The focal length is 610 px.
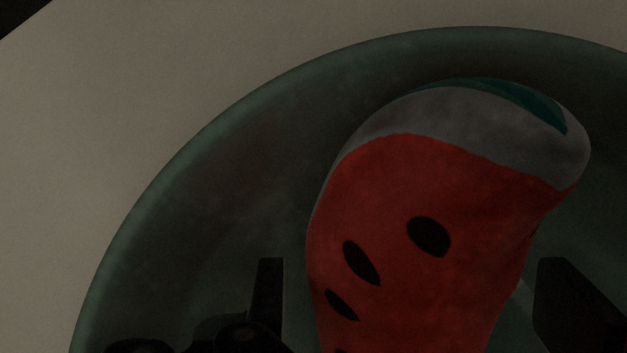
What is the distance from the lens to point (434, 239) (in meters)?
0.12

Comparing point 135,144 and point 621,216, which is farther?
point 135,144

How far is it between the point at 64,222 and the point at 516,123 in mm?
168

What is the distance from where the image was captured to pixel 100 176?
8.40 inches

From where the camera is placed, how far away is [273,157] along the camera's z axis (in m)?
0.14

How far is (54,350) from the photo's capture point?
210 mm

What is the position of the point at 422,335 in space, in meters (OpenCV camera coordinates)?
(0.025, 0.036, 0.140)

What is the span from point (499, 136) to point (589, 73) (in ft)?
0.14

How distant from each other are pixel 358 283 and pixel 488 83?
0.05 meters

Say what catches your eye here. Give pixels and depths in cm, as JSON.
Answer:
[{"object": "watermelon slice toy", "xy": [464, 237], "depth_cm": 11.4}]

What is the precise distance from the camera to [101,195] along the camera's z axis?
21.3cm

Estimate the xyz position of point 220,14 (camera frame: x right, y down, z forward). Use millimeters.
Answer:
(-33, -57, 216)

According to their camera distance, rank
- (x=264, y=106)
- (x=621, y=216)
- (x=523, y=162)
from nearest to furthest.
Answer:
(x=523, y=162), (x=264, y=106), (x=621, y=216)

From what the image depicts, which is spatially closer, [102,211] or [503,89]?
[503,89]

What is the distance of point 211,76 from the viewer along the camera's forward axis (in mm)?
215

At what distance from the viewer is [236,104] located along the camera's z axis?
0.406ft

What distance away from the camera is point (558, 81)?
0.433ft

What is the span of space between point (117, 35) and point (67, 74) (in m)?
0.02
